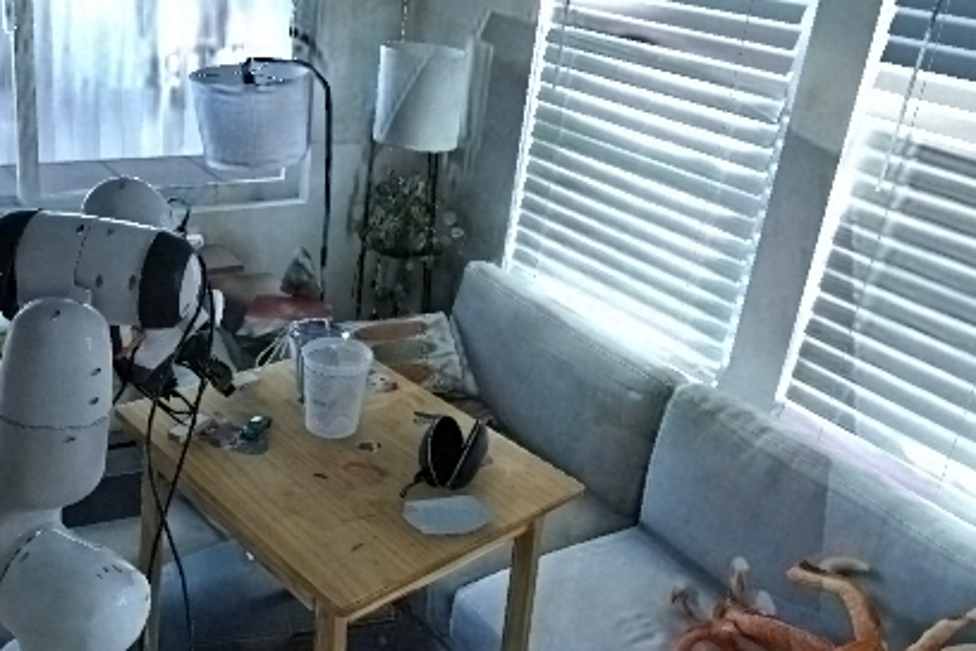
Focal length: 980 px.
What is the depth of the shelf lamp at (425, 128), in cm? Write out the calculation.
True size ≈ 25.2 cm
Edge pixels: (375, 122), (459, 132)
Size in pixels = √((459 - 375)² + (132 - 122)²) = 85 px
Distance from the camera = focal length · true size / size in pixels = 980 · 25.2 / 85 = 290.5 cm
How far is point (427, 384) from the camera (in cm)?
273.0
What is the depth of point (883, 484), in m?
1.934
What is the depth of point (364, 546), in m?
1.344
